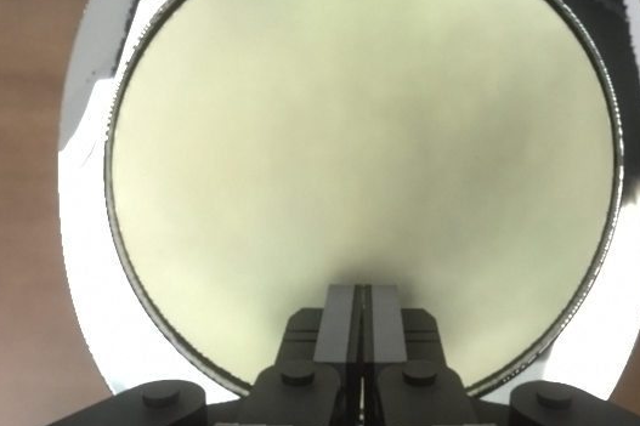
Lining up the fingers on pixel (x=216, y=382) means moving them 1.2 inches left and 0.4 inches down.
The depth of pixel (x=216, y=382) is 6.2 inches.
